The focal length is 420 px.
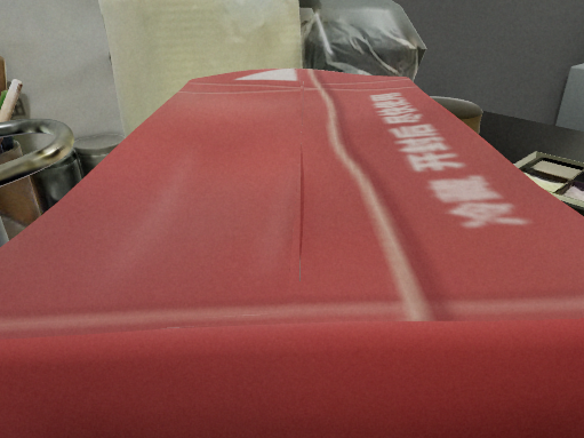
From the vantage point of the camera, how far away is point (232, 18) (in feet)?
1.388

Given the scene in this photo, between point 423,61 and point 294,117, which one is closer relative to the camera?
point 294,117

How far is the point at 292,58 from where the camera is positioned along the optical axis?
47.9 cm

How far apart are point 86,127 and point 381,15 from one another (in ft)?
1.531

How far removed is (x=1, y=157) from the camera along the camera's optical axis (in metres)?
0.507

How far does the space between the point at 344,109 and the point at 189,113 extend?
0.031 metres

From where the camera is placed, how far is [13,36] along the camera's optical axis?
1.866ft

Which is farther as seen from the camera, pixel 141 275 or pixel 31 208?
pixel 31 208

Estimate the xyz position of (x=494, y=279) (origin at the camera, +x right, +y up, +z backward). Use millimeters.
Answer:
(16, -5, -33)

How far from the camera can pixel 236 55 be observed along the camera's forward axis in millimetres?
443

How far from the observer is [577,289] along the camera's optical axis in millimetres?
31

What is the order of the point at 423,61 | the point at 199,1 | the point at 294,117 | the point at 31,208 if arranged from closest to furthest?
the point at 294,117 < the point at 199,1 < the point at 31,208 < the point at 423,61

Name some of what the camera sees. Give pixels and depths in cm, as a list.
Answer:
- utensil handle [18, 85]: 47.8 cm

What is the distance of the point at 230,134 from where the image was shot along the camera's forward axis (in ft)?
0.241

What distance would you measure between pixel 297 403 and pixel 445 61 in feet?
4.483

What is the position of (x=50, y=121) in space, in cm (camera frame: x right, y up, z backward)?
(-14.0, 5.7, -25.2)

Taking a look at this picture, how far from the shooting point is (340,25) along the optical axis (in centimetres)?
49.7

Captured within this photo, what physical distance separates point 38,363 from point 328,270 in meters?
0.021
